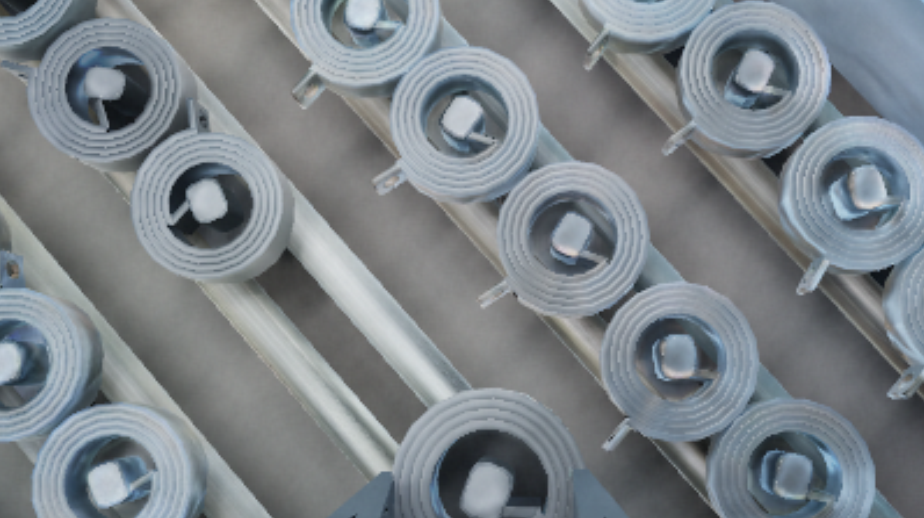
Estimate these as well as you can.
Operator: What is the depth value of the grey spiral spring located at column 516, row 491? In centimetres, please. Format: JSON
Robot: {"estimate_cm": 11.5}
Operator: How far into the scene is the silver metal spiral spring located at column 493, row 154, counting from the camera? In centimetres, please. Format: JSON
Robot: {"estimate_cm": 14.5}
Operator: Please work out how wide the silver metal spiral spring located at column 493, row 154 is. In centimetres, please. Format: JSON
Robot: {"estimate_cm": 2.1}
